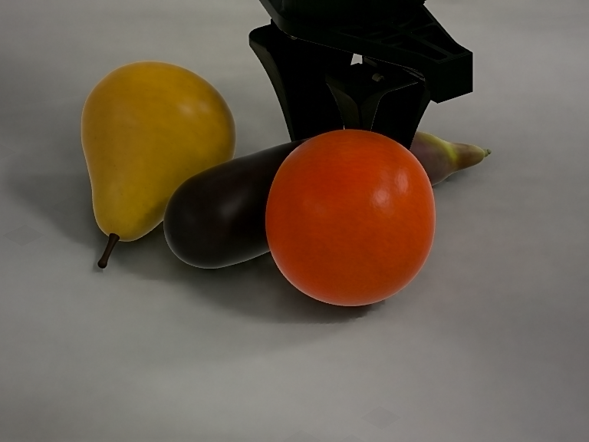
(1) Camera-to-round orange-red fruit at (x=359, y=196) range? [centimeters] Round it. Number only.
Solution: 100
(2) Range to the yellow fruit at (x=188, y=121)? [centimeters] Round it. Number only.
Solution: 107
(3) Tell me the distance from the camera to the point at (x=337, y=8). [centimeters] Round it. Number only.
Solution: 104
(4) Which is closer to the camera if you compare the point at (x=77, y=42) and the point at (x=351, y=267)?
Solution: point at (x=351, y=267)
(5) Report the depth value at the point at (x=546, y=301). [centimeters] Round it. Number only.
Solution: 105
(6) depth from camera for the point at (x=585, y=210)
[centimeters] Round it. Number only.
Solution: 112
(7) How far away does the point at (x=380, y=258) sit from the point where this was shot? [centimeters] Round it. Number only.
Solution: 100
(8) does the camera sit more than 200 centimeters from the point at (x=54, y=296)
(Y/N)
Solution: N
